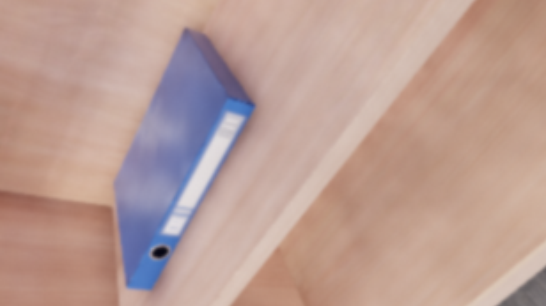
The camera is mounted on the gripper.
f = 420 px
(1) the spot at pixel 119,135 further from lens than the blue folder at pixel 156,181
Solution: Yes
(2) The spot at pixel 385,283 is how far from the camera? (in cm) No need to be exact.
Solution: 80 centimetres
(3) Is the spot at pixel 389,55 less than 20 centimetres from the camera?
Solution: No
